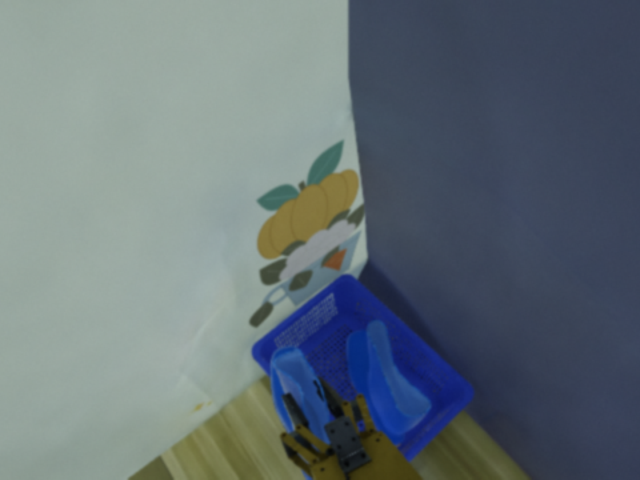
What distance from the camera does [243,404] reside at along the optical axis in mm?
1038

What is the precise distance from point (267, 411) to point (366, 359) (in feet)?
0.737

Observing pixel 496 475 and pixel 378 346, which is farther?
pixel 496 475

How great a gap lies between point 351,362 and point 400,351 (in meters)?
0.119

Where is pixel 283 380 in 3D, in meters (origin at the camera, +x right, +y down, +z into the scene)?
(-0.047, 0.182, 0.660)

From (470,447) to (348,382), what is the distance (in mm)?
253

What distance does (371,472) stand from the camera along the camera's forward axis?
0.480 meters

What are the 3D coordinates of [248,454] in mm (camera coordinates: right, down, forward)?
(-137, 413, 984)

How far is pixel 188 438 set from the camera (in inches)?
39.54

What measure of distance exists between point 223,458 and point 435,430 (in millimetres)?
404

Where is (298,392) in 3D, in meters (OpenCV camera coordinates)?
(-0.027, 0.189, 0.633)

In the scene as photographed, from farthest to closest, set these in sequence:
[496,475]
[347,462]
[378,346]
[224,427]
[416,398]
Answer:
[224,427], [496,475], [378,346], [416,398], [347,462]

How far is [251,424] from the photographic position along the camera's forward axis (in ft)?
3.330

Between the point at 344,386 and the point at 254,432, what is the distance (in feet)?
0.664

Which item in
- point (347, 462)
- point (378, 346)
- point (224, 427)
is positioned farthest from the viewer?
point (224, 427)

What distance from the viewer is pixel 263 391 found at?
3.451 ft

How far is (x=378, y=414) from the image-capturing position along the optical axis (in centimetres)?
94.3

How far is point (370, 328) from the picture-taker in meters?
0.841

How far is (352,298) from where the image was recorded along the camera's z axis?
1099 millimetres

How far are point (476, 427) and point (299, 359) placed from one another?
1.649 feet

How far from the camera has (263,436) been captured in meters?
1.001

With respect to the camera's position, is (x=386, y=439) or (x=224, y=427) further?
(x=224, y=427)
